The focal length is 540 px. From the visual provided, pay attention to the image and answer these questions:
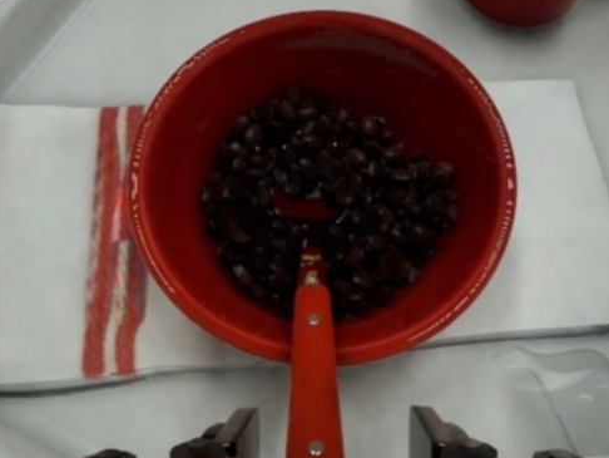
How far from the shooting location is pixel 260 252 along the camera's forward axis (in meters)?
0.256

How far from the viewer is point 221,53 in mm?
248

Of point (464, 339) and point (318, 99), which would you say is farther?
point (318, 99)

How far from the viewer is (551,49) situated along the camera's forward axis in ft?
1.030

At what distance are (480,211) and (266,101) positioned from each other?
4.91 inches

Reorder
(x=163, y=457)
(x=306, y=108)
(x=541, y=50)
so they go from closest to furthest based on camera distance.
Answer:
(x=163, y=457) → (x=306, y=108) → (x=541, y=50)

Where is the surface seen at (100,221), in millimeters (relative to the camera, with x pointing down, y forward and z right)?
(-4, 279, -102)

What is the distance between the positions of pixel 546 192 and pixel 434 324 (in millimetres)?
124

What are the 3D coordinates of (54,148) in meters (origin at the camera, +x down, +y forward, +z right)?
(-0.042, 0.287, -0.129)

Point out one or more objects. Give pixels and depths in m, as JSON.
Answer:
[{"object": "dark beans", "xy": [365, 264], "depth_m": 0.257}, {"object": "spoon", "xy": [323, 427], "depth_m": 0.165}]

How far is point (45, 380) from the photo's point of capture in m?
0.253

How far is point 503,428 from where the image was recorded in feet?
0.815

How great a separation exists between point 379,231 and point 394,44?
90mm

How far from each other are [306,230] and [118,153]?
0.113m

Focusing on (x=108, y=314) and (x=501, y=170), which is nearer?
(x=501, y=170)

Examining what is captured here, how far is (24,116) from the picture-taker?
0.949 feet

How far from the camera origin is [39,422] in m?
0.256

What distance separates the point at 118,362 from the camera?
256 millimetres
